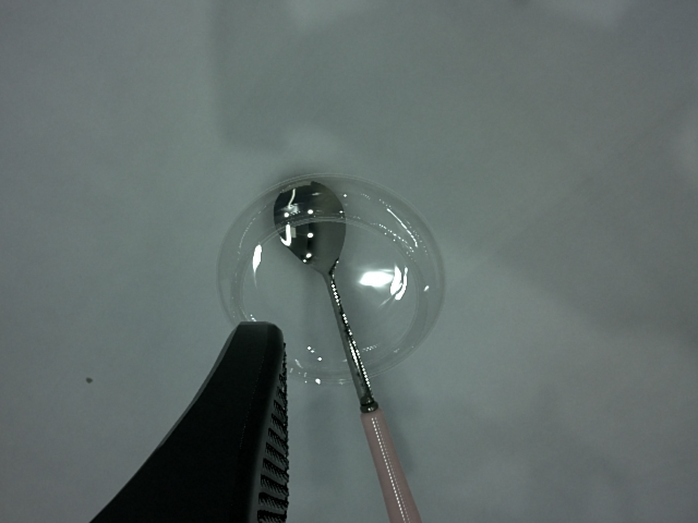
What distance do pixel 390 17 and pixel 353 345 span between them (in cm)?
12.3

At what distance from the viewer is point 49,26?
332 millimetres

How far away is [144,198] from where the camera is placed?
1.186ft

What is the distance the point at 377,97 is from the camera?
340 millimetres

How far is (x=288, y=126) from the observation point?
1.136 feet

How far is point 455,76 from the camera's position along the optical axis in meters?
0.336

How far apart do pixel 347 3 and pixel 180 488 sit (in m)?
0.268

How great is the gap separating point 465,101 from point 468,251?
61 millimetres

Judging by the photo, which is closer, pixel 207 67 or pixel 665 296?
pixel 207 67

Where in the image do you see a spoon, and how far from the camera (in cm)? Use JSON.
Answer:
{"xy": [314, 236], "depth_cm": 35.9}

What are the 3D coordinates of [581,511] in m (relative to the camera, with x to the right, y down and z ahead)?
(0.106, 0.114, 0.424)

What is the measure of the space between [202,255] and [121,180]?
0.043 metres

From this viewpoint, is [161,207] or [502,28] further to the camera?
[161,207]

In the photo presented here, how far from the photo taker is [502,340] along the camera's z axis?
0.385 meters

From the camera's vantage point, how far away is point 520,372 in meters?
0.391

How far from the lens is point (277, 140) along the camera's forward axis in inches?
13.73

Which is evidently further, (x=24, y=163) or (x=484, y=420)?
(x=484, y=420)

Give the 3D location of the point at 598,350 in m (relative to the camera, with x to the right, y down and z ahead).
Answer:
(0.103, 0.037, 0.385)
